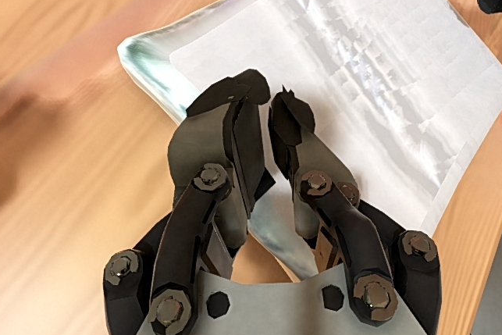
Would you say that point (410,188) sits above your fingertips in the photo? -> no
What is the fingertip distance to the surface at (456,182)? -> ~0.165 m
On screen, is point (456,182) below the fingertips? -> yes
